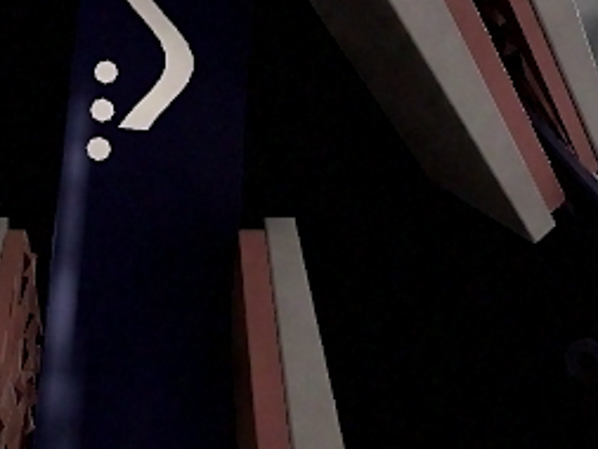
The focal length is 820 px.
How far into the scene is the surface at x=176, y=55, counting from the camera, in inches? Close to 4.1 inches.
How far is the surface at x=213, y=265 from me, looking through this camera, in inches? Maybe 4.0 inches.
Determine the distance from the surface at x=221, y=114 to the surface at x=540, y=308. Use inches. Looks like 2.3 inches.
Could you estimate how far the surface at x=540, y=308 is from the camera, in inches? About 5.1 inches from the camera.
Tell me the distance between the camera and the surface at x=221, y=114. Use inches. Estimated at 4.1 inches.
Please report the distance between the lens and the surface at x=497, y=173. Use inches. Looks like 3.8 inches.
